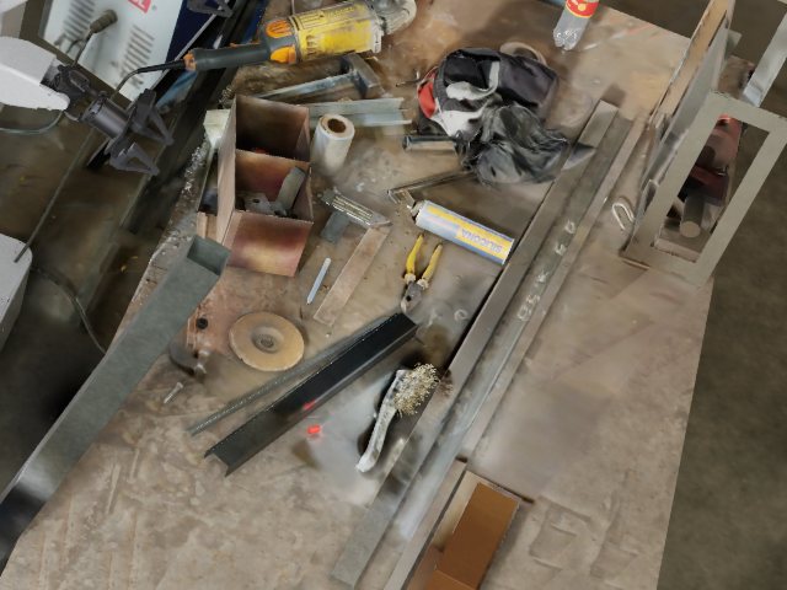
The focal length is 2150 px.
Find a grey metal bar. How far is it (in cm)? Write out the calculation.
Pixel: (73, 444)
Edges: (84, 382), (119, 408)
Size in the image = sqrt((119 - 84)^2 + (408 - 382)^2) = 44 px
True size: about 7.2 cm
Depth = focal length * true size / size in the image = 2150 * 7.2 / 44 = 351.8 cm
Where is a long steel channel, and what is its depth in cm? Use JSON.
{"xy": [347, 575], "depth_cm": 374.0}
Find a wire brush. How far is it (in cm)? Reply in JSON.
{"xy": [403, 390], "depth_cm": 404.1}
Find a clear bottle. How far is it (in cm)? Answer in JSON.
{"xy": [569, 25], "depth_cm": 486.0}
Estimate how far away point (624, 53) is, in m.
4.97
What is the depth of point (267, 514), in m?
3.81
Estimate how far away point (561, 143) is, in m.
4.63
